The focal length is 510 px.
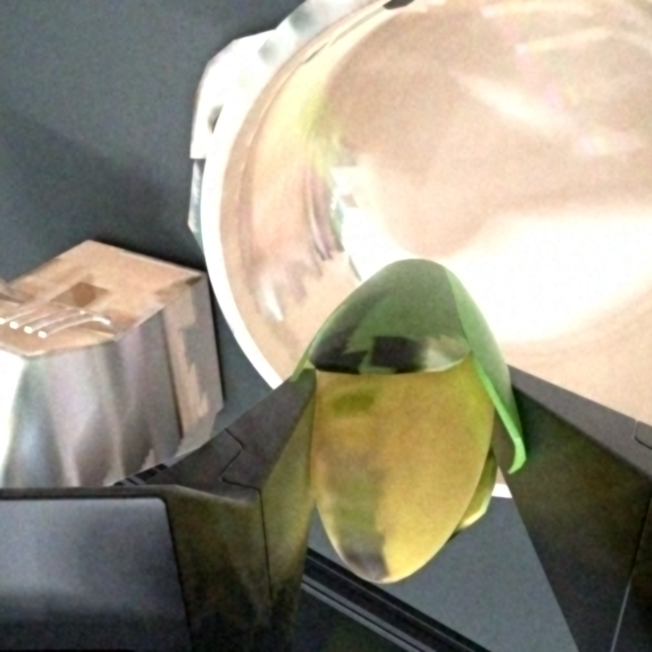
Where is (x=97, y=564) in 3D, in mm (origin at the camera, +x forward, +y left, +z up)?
(37, 17, -17)

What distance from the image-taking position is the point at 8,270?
0.328 meters

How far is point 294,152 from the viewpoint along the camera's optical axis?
14.2 centimetres

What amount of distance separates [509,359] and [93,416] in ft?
0.523

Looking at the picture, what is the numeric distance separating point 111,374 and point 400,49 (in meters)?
0.159

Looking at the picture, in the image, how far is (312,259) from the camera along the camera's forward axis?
16.5 centimetres

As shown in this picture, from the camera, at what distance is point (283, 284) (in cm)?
15.1

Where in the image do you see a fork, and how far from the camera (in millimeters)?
(37, 311), 178 millimeters

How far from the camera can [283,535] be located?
0.231 ft

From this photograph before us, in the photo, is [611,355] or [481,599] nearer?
[611,355]

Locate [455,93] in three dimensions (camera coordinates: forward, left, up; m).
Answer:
(0.133, -0.034, 0.060)

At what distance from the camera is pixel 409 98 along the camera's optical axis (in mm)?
138

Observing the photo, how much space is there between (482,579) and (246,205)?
0.279 m

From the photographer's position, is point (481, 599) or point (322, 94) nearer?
point (322, 94)

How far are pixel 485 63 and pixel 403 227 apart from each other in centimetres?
5.1

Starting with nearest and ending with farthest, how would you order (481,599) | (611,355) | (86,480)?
(611,355) → (86,480) → (481,599)

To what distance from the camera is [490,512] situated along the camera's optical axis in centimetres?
27.2

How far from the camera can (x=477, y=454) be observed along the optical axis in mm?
86
